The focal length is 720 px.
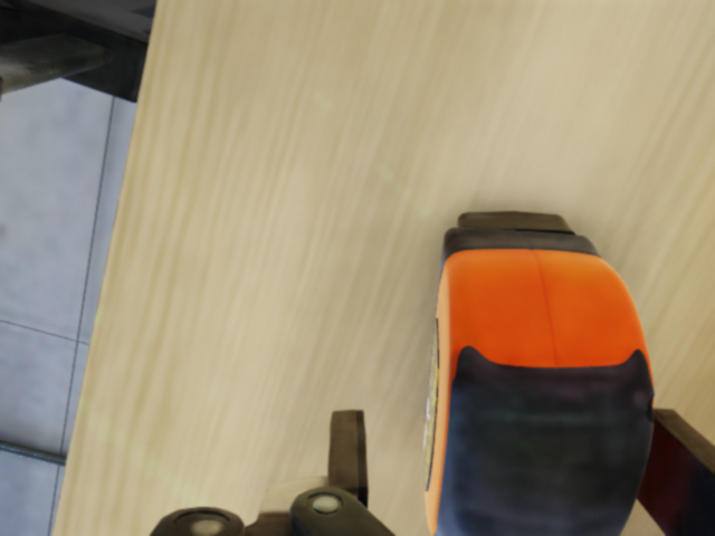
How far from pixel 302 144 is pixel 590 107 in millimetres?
79

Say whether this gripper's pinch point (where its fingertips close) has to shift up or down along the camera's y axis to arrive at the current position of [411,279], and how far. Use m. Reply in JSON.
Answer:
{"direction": "up", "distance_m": 0.037}

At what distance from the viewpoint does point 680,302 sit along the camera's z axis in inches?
8.35

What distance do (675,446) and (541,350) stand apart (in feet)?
0.107

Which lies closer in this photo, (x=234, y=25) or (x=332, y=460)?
(x=332, y=460)

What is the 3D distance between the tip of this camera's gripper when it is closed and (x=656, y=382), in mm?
82

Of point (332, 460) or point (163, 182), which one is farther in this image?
point (163, 182)

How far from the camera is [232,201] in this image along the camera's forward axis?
0.680 feet

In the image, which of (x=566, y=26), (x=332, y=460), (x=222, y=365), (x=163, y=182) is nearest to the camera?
(x=332, y=460)

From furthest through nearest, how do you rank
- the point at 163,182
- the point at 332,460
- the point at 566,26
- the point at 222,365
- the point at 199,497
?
1. the point at 199,497
2. the point at 222,365
3. the point at 163,182
4. the point at 566,26
5. the point at 332,460

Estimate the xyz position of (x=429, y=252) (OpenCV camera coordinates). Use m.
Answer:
(0.021, -0.004, 0.210)

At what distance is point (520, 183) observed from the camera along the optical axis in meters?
0.201

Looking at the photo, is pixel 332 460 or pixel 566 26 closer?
pixel 332 460

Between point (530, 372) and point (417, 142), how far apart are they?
0.263 ft

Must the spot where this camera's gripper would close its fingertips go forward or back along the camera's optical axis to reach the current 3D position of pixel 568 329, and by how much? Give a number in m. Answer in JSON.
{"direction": "back", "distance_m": 0.019}

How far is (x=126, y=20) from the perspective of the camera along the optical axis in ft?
0.872

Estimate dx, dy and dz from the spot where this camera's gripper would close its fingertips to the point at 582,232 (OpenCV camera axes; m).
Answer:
(0.033, -0.050, 0.038)

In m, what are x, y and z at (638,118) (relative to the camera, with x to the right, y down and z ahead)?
(0.075, -0.040, 0.193)

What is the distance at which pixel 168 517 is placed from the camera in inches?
4.34

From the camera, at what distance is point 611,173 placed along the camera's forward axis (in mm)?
199

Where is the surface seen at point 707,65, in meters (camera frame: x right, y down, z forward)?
(0.091, -0.053, 0.187)

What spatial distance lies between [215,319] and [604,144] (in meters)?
0.125

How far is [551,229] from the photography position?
0.191m

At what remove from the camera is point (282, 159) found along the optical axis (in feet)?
0.662

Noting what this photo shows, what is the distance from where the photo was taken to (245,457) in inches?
9.51

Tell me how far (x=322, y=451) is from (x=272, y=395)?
0.026m

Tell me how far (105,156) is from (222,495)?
1141 millimetres
